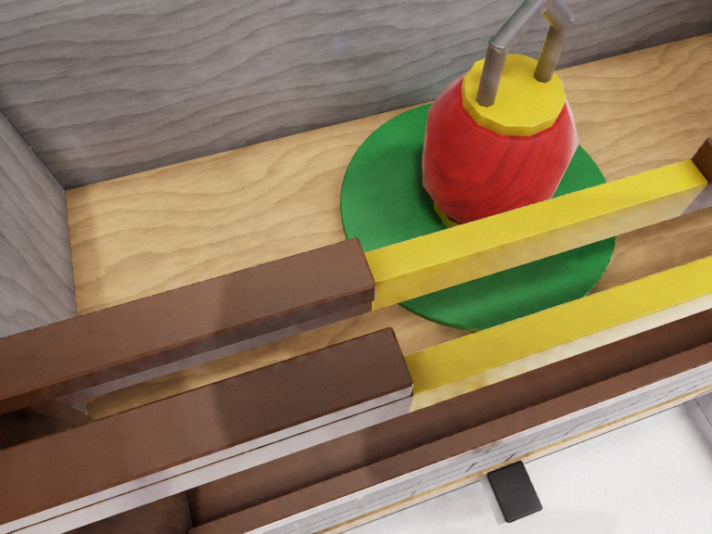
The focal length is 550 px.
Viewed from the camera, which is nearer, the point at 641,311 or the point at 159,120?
the point at 641,311

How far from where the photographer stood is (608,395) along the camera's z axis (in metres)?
0.121

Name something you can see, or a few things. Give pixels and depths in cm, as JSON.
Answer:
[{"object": "lantern", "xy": [525, 127], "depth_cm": 10.4}]

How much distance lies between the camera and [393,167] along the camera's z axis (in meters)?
0.149

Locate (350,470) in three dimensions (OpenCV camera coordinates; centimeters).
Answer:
(-0.1, 4.2, 11.5)

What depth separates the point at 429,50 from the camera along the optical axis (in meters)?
0.147

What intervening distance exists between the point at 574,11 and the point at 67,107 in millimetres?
132

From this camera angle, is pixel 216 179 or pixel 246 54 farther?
pixel 216 179

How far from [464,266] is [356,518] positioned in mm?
139

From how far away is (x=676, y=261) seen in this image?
13.6 cm

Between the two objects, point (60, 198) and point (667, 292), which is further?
point (60, 198)

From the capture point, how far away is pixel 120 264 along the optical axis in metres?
0.139

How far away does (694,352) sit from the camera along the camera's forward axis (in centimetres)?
12.5

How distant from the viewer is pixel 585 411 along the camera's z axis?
0.411 feet

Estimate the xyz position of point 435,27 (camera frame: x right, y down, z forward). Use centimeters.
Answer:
(2.0, -6.1, 14.1)

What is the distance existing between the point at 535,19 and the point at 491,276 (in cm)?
6.0

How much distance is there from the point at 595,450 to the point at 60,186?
0.213 m

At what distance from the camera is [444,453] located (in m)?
0.116
